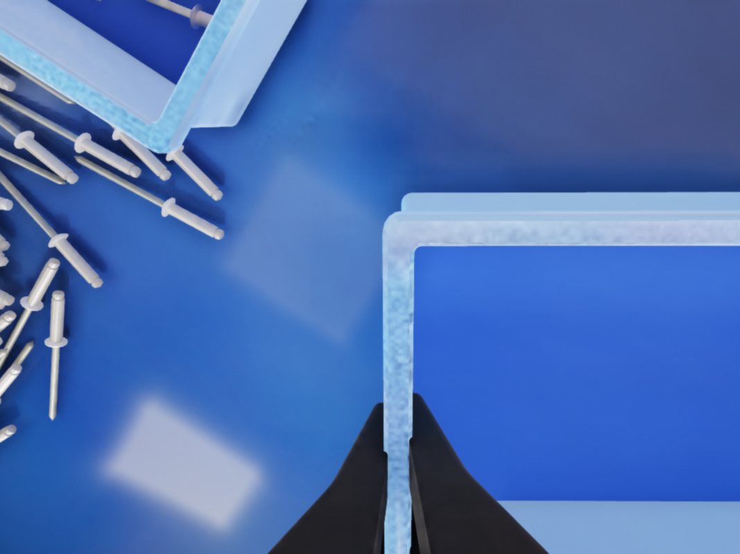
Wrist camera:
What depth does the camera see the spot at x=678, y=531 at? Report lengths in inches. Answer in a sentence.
The distance between the lens and the spot at x=678, y=531 is 5.4 inches.
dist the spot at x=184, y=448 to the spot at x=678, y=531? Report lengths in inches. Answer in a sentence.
Between the spot at x=184, y=448 and the spot at x=678, y=531, the distance is 5.9 inches.
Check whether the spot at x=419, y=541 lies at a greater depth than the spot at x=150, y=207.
No
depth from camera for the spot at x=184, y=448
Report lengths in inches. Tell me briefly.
The spot at x=184, y=448 is at a depth of 7.1 inches.
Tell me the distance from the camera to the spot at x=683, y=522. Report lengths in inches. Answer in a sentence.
The camera's distance to the spot at x=683, y=522 comes out to 5.5 inches.
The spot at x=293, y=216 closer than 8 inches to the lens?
Yes
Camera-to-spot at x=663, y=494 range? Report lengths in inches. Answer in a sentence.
In this image, the depth of the spot at x=663, y=494 is roughly 5.7 inches.
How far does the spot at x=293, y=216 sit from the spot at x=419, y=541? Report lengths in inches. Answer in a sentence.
The estimated distance from the spot at x=293, y=216 to the spot at x=419, y=541 is 4.1 inches.
